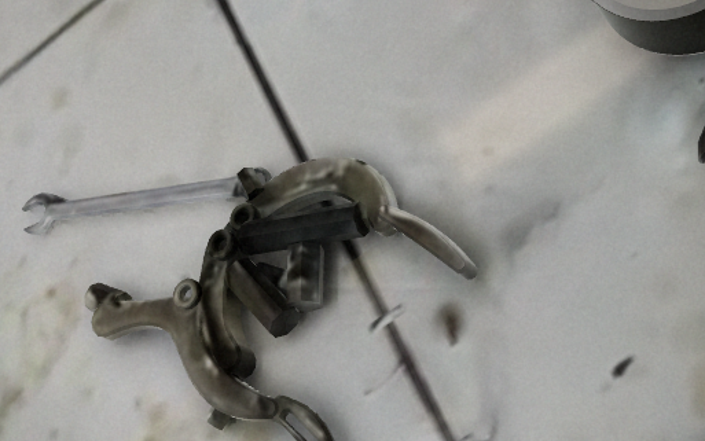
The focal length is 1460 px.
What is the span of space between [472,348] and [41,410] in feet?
0.64

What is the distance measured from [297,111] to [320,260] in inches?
2.81

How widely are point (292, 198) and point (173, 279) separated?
0.06 m

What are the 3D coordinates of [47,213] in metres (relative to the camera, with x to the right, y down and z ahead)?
(-0.133, -0.003, 0.636)

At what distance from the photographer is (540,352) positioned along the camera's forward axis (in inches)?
19.93

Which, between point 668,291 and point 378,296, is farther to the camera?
point 378,296

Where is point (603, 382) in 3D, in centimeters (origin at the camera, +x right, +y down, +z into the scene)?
(8.5, 5.5, 49.1)

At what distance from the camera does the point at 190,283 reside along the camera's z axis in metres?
0.57

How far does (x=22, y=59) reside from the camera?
2.234 feet

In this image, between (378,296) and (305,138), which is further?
(305,138)

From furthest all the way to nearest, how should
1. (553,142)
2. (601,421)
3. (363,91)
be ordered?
(363,91) > (553,142) > (601,421)

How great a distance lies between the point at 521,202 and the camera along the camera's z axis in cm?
52.9

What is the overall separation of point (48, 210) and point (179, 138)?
69mm

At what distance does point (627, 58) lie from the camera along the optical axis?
1.730 feet

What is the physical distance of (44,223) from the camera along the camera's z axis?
635mm

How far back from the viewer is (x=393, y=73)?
57.5 centimetres

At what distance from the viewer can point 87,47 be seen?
66.3 cm

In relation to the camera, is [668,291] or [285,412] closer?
[668,291]

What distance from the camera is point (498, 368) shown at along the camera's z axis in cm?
51.2

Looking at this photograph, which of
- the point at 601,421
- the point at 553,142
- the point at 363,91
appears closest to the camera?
the point at 601,421

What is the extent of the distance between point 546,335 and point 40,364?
227 millimetres

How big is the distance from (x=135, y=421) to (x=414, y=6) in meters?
0.20

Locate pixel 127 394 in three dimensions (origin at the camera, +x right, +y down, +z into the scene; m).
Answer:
(-0.091, 0.070, 0.587)
